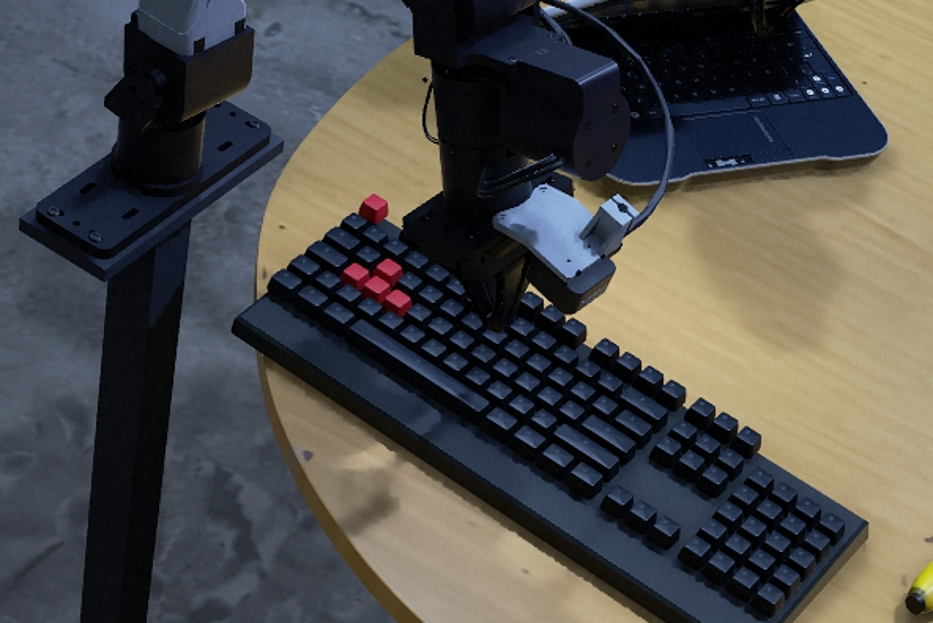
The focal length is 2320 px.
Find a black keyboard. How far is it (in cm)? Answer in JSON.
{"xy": [355, 328], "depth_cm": 162.5}
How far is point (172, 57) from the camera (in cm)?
159.5
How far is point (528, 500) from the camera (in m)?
1.558
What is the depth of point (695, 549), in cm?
153.0
